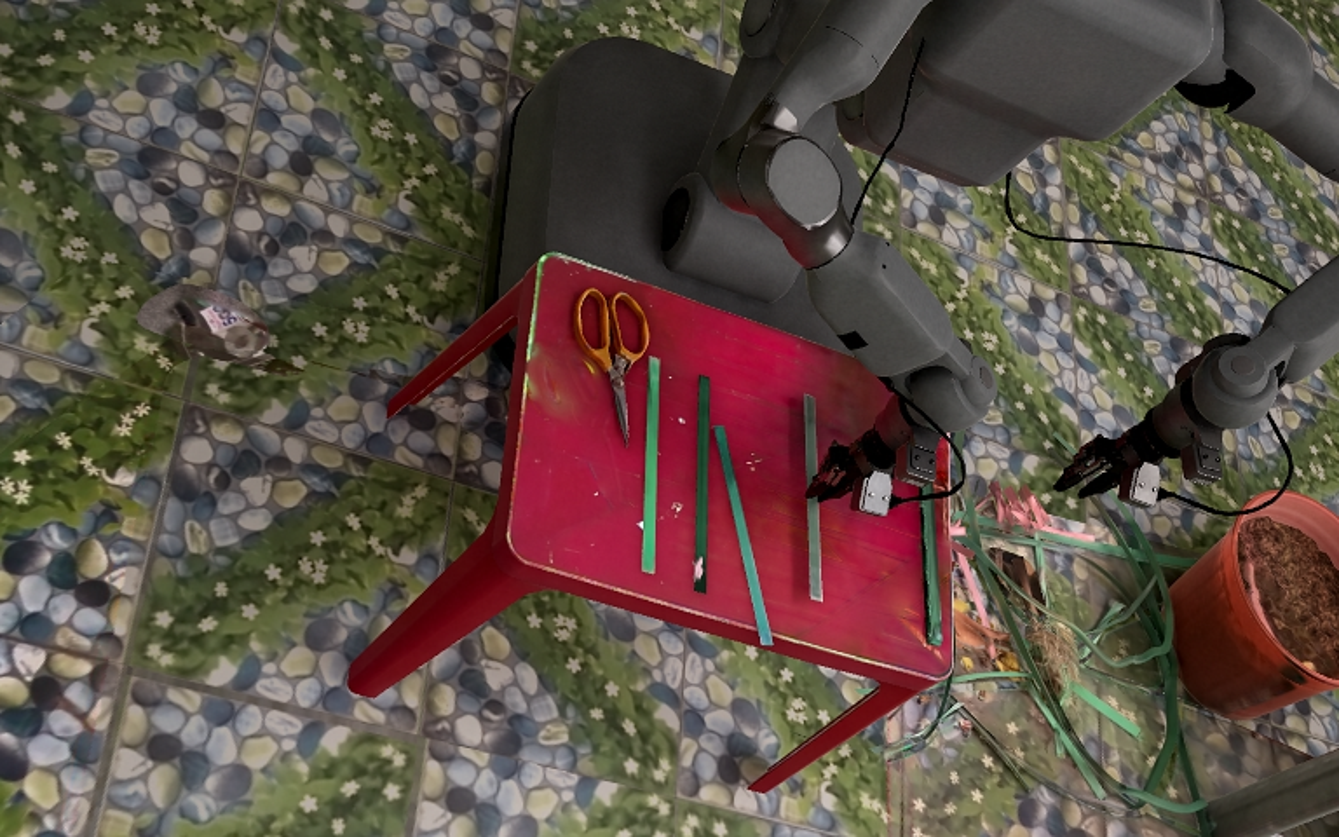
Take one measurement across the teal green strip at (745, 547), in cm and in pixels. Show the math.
True span ~ 29.0 cm
Opposite edges: (717, 425), (767, 644)
Apparent span = sqrt((767 - 717)**2 + (644 - 425)**2) = 225 px
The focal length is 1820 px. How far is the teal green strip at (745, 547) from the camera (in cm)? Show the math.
Depth = focal length * true span / apparent span = 1820 * 29.0 / 225 = 234.6 cm
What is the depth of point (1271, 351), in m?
2.093
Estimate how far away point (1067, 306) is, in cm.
354.2
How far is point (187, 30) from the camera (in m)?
2.822
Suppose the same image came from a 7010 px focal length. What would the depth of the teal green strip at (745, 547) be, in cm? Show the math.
Depth = focal length * true span / apparent span = 7010 * 29.0 / 225 = 903.5 cm
